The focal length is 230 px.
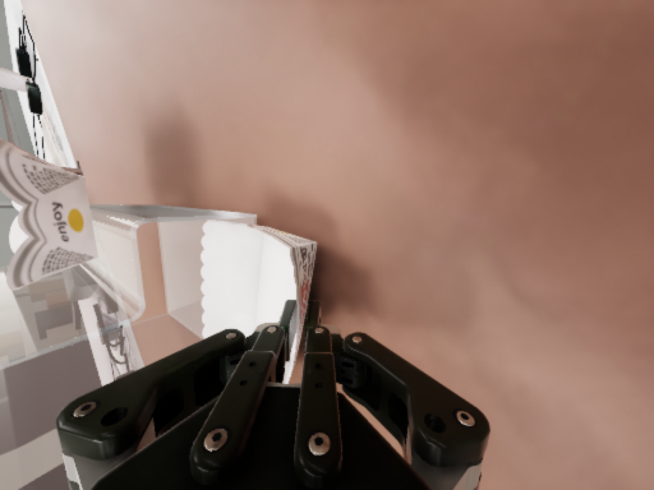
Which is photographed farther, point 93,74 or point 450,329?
point 93,74

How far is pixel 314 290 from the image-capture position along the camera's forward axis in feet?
0.565

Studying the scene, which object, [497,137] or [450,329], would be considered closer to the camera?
[497,137]

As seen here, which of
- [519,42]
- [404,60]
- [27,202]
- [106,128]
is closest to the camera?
[519,42]

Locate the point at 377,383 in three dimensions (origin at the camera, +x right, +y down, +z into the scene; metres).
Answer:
(0.023, 0.063, 0.104)

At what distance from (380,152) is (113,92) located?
49.5 cm

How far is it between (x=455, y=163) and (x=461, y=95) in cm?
3.0

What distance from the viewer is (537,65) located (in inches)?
3.47

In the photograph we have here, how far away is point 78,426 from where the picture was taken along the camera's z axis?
0.207ft

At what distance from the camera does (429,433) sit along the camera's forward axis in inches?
2.54

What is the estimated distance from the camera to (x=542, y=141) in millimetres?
90

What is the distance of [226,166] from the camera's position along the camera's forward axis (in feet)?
0.712

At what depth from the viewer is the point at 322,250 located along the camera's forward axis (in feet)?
0.534

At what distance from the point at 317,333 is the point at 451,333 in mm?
70

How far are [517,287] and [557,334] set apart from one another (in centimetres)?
2.3

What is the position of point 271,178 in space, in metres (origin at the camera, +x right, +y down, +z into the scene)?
(-0.044, -0.054, 0.183)

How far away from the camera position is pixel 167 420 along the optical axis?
8.6cm

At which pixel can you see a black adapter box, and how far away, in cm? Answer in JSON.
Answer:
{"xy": [35, 100], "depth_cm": 84.0}
